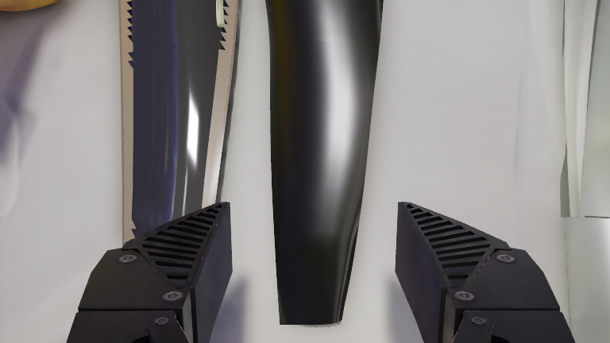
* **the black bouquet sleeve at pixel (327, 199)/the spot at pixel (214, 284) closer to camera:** the spot at pixel (214, 284)
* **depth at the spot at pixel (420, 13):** 29.2 cm
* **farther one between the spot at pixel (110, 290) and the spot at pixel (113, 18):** the spot at pixel (113, 18)
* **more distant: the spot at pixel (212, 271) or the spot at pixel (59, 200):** the spot at pixel (59, 200)
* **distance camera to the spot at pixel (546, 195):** 26.8 cm
